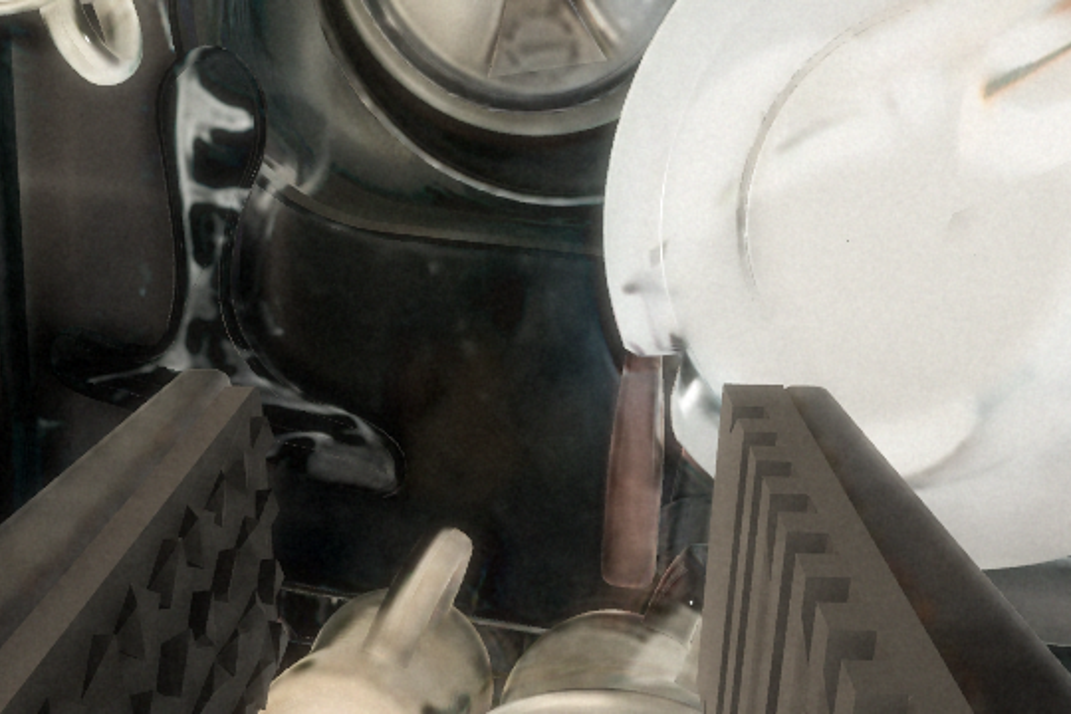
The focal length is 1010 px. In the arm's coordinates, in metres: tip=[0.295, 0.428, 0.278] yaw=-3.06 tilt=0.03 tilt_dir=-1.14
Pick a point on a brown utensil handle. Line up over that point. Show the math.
Brown utensil handle: at (633, 411)
Spot straight below the gripper: (556, 117)
Offset right in the image ≈ 0.034 m
Offset up in the image ≈ -0.109 m
Image right, in the arm's axes = (cos(yaw), sin(yaw)) = (cos(-3.06), sin(-3.06)) = (-0.997, -0.082)
Image up, in the arm's axes = (-sin(yaw), cos(yaw)) = (0.082, -0.997)
Move = offset right × image right + offset up × image up = 0.034 × (-0.997, -0.082) + (-0.109) × (0.082, -0.997) = (-0.043, 0.106) m
New position = tip + move = (0.295, 0.428) + (-0.043, 0.106) = (0.252, 0.534) m
Length of the move = √((-0.043)² + 0.106²) = 0.114 m
Lined up already (within 0.02 m)? 0.114 ≥ 0.02, so no
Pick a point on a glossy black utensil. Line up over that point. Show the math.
Glossy black utensil: at (203, 195)
Spot straight below the gripper: (556, 117)
Offset right in the image ≈ -0.131 m
Offset up in the image ≈ -0.027 m
Image right, in the arm's axes = (cos(yaw), sin(yaw)) = (cos(-3.06), sin(-3.06)) = (-0.997, -0.082)
Image up, in the arm's axes = (-sin(yaw), cos(yaw)) = (0.082, -0.997)
Move = offset right × image right + offset up × image up = -0.131 × (-0.997, -0.082) + (-0.027) × (0.082, -0.997) = (0.128, 0.038) m
New position = tip + move = (0.295, 0.428) + (0.128, 0.038) = (0.423, 0.466) m
Length of the move = √(0.128² + 0.038²) = 0.134 m
Lined up already (within 0.02 m)? 0.134 ≥ 0.02, so no
